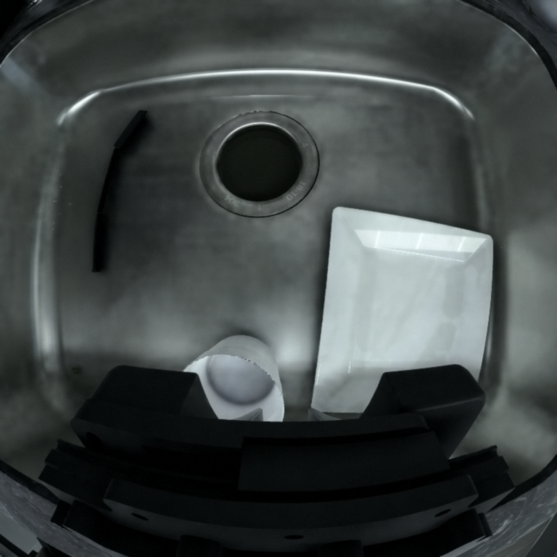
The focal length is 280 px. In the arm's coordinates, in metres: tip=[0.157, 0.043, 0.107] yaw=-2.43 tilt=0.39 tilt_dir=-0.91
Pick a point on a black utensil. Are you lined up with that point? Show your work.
Black utensil: at (139, 118)
Spot straight below the gripper: (282, 363)
Gap right in the image ≈ -0.152 m
Gap up in the image ≈ 0.248 m
Image right, in the arm's axes = (cos(yaw), sin(yaw)) = (cos(-2.43), sin(-2.43)) = (-0.757, -0.653)
Image up, in the arm's axes = (-sin(yaw), cos(yaw)) = (0.653, -0.757)
Move = gap right · image right + gap up · image up = -0.152 · (-0.757, -0.653) + 0.248 · (0.653, -0.757) = (0.277, -0.088) m
Target = tip + move = (0.157, 0.043) + (0.277, -0.088) = (0.434, -0.045) m
Length of the move = √(0.277² + (-0.088)²) = 0.291 m
Lined up (within 0.02 m)? 0.291 ≥ 0.02, so no
